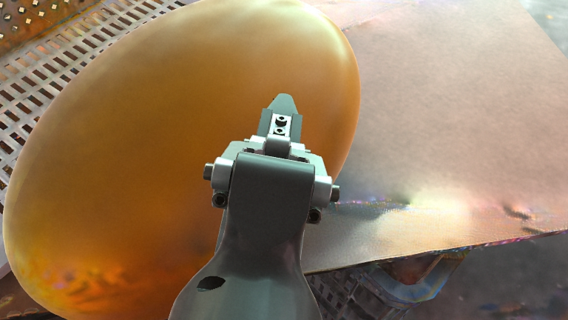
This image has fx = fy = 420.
Please verify whether the lens is less than 0.1 m from point (149,238). (yes/no)
Answer: no
Please verify whether the lens is less than 0.5 m from point (236,66). (yes/no)
Answer: yes
Please verify whether the lens is less than 0.4 m from point (286,13). (yes/no)
Answer: yes
Please verify whether the lens is less than 0.3 m from point (320,178). (yes/no)
Answer: yes
Please verify whether the lens is less than 0.1 m from point (296,131). (yes/no)
Answer: no
Please verify whether the lens is less than 0.2 m from point (266,172). (yes/no)
Answer: yes
How far away does point (188,116) sit from the point where this was shot? (in meters) Just the number.
Answer: 0.275
